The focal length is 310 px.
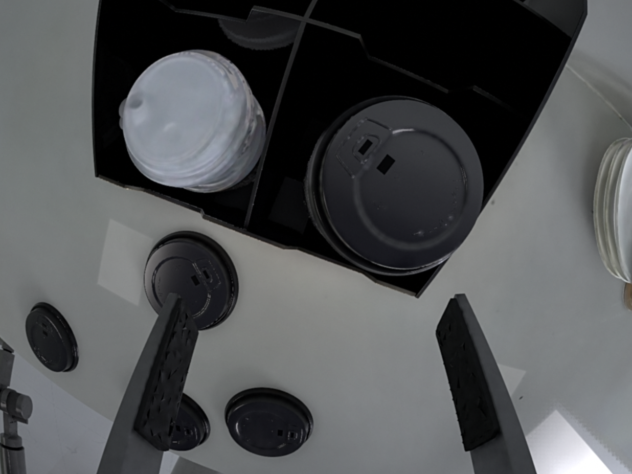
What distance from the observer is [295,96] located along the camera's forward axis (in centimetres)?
18.9

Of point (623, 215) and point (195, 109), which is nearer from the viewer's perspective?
point (195, 109)

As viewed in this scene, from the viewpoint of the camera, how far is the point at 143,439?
68mm

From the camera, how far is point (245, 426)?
0.261 metres

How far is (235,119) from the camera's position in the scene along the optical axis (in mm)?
173

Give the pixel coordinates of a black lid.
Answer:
[405,196]

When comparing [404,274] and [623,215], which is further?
[623,215]

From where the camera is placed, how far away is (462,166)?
13.3 centimetres

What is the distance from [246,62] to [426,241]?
0.190 metres

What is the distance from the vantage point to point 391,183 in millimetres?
135

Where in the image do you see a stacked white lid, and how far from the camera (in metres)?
[165,108], 0.162 metres

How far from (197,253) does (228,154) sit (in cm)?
9.6

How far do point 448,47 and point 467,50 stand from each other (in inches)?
0.53

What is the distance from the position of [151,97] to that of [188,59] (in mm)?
33

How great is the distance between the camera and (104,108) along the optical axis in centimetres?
17.0

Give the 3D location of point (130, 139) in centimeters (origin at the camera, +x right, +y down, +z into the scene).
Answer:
(-11.4, -6.0, 16.4)

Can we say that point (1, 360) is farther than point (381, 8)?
Yes

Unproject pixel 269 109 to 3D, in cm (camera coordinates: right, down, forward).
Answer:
(-3.8, -10.2, 23.5)

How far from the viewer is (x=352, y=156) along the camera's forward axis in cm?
13.2
